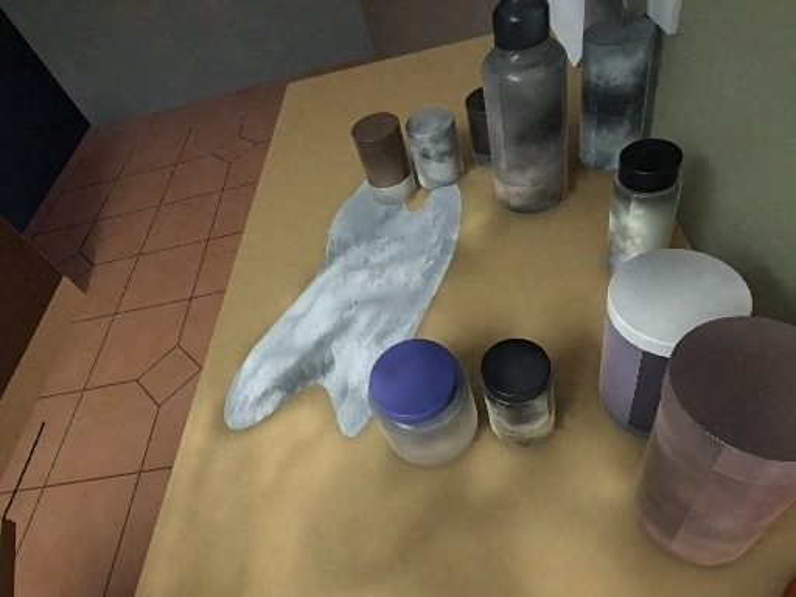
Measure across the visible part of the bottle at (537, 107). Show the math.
True span ≈ 8.2 cm
Opposite edges: (485, 107), (567, 107)
Apparent span = 567 - 485 = 82 px
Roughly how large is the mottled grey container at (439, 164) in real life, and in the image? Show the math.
True span ≈ 9.8 cm
Opposite edges: (426, 108), (445, 186)
Apparent span = √((445 - 426)² + (186 - 108)²) = 80 px
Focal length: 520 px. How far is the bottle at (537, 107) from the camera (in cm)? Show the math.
Depth = focal length × true span / apparent span = 520 × 8.2 / 82 = 52.0 cm
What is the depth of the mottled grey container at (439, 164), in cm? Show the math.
Depth = focal length × true span / apparent span = 520 × 9.8 / 80 = 63.7 cm
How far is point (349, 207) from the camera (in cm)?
65.5
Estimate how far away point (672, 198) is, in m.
0.430
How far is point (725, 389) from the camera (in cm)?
24.2
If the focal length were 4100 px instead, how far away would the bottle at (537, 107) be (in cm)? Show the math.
Depth = focal length × true span / apparent span = 4100 × 8.2 / 82 = 410.0 cm
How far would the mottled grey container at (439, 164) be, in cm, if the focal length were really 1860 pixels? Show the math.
Depth = focal length × true span / apparent span = 1860 × 9.8 / 80 = 227.8 cm
